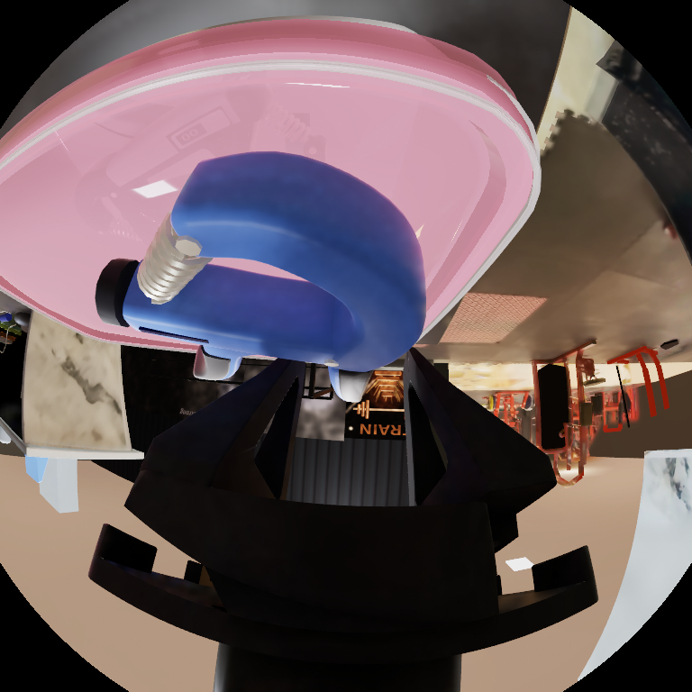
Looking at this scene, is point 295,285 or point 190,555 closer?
point 190,555

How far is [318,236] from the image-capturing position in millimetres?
34

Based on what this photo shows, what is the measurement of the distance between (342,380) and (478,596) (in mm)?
82

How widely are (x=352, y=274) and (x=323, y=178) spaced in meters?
0.015

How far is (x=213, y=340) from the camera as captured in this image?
0.231 feet

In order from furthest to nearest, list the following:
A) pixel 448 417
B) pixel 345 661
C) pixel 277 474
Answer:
1. pixel 277 474
2. pixel 448 417
3. pixel 345 661

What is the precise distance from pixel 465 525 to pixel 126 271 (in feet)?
0.327

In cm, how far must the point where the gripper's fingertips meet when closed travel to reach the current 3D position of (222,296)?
6.6

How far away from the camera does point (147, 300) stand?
0.201ft

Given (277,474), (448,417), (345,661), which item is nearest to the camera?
(345,661)

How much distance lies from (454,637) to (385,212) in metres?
0.068

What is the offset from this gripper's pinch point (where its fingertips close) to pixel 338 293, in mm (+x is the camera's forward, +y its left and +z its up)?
(-74, 5, 13)

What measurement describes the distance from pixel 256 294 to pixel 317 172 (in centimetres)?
4.3

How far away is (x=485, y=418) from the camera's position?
0.063m

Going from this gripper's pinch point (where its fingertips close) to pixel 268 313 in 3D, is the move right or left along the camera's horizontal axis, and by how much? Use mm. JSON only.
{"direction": "left", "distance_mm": 24}

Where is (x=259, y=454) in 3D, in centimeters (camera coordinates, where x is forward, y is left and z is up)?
(9.6, 3.2, -4.1)

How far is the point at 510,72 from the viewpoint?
73mm

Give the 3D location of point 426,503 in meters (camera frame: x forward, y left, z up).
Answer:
(0.076, -0.025, -0.049)

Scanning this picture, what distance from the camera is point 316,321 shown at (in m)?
0.074

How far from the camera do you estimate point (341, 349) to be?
72 millimetres

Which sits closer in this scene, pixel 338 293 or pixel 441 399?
pixel 338 293

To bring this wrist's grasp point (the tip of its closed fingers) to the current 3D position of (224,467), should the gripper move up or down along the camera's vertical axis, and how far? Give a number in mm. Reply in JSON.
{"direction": "down", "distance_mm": 20}

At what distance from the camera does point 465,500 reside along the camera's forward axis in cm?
5.0

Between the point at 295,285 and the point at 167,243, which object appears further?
the point at 295,285

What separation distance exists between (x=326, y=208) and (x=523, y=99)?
0.154 meters

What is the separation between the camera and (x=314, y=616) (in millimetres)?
28

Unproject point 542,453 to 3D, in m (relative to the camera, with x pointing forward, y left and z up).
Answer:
(0.048, -0.043, -0.024)
